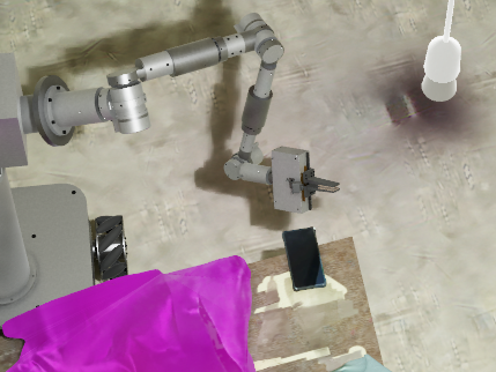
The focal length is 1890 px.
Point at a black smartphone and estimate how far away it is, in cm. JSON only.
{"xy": [300, 243], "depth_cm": 460.6}
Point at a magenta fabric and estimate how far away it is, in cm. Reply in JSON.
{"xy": [86, 342], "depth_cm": 443.9}
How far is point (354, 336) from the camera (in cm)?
450.8
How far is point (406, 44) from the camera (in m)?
5.893
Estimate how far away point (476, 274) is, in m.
5.515
